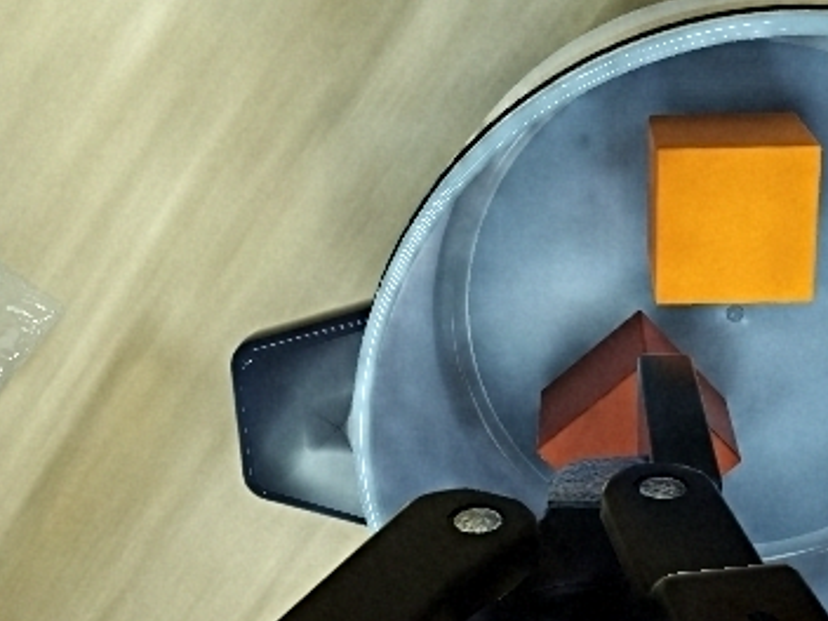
the orange block at (760, 203) aperture needed: 28 millimetres.
